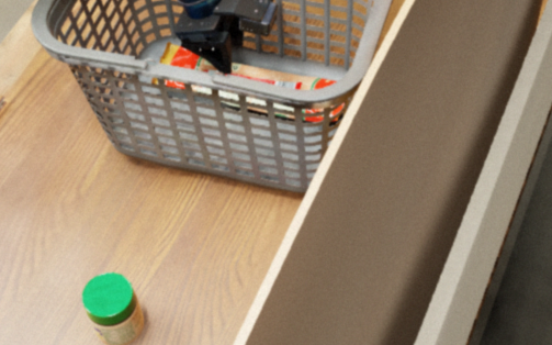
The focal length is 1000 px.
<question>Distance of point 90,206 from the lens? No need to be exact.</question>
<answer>Point 90,206 has a depth from the camera of 5 ft.</answer>
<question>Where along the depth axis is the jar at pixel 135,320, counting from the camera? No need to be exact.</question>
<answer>In this image, the depth of the jar at pixel 135,320 is roughly 4 ft.</answer>
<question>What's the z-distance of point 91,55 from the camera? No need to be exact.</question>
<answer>Point 91,55 lies at roughly 4 ft from the camera.</answer>
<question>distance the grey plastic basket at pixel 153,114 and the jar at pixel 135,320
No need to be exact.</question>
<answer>From the grey plastic basket at pixel 153,114 to the jar at pixel 135,320 it is 1 ft.</answer>
